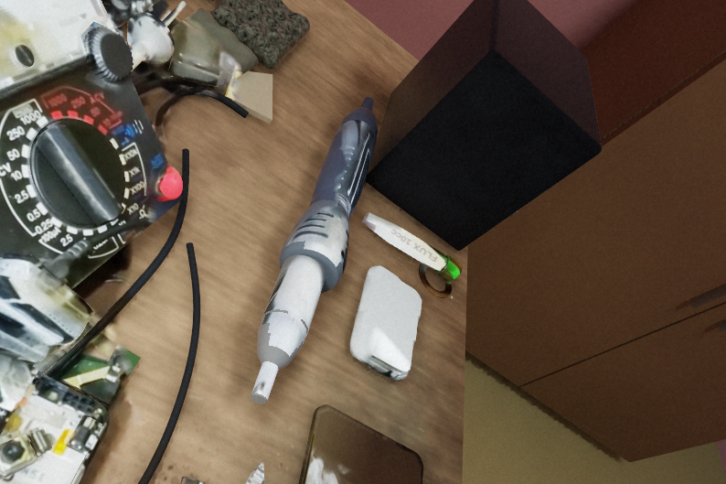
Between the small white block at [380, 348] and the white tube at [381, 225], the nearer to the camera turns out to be the small white block.
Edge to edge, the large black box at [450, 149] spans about seventeen centimetres.
